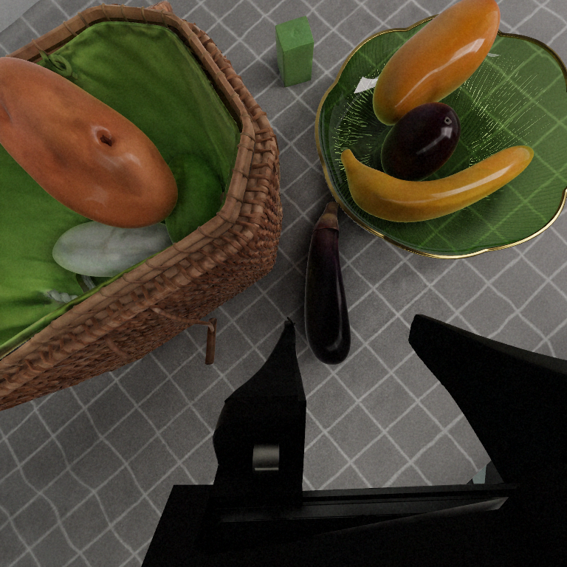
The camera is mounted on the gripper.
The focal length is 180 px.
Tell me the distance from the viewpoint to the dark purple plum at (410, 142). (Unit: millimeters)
Roughly 162 mm from the viewpoint.

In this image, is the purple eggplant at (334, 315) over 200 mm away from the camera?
no

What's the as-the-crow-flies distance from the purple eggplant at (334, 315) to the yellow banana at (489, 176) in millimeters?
About 191 mm, straight-line.

